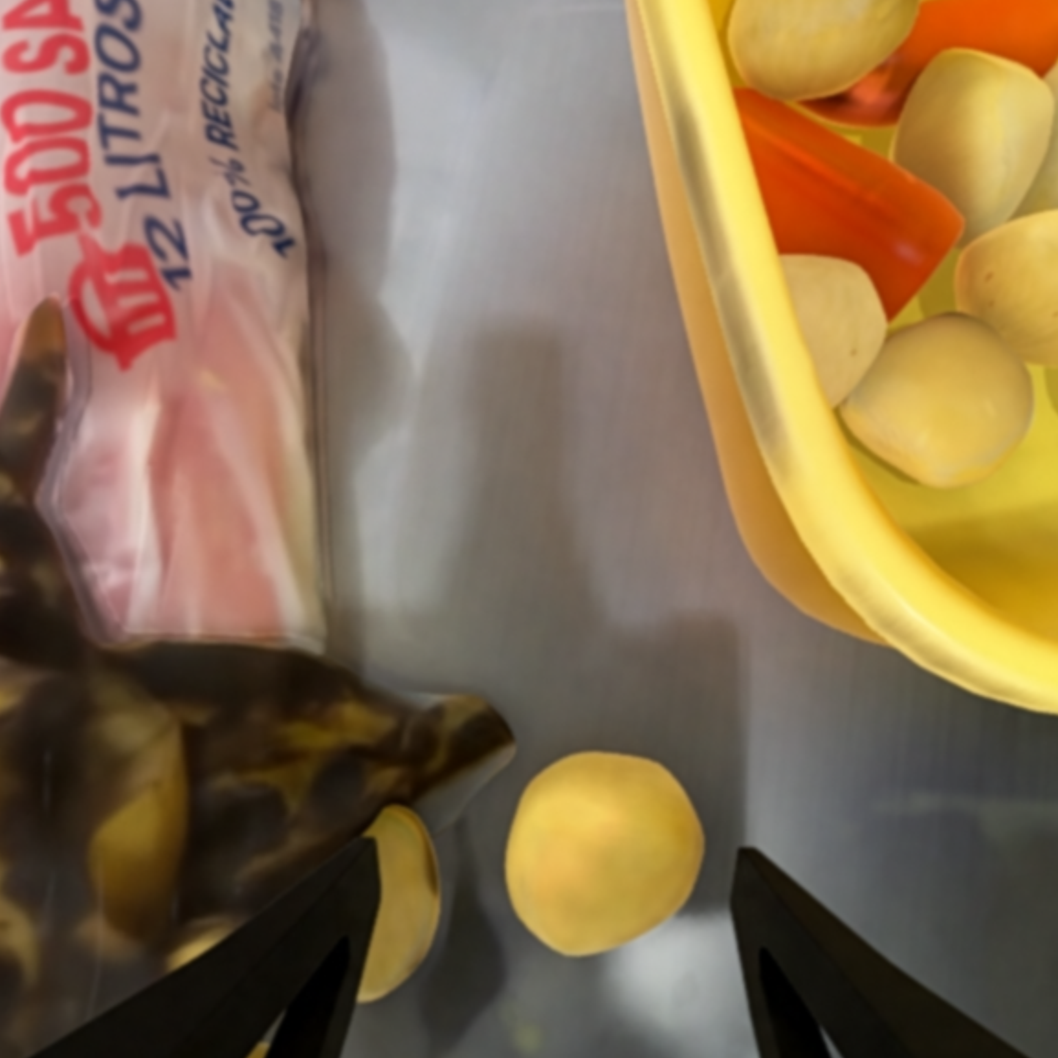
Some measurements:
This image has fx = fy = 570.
The estimated width of the yellow potato at column 609, row 822 is 45 millimeters.
